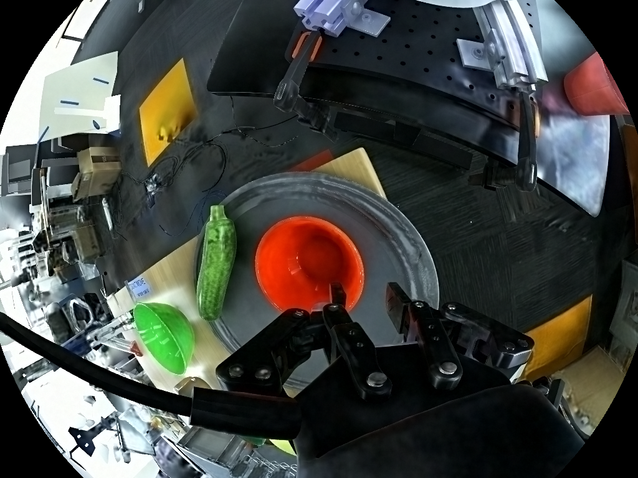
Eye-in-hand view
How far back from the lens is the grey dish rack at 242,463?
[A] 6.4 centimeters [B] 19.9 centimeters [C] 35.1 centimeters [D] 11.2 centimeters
C
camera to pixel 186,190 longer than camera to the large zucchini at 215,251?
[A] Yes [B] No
A
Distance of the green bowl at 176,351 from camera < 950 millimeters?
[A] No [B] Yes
B
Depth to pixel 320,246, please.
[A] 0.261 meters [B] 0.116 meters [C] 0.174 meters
A
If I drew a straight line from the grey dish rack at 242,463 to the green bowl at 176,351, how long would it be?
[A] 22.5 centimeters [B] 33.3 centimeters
B
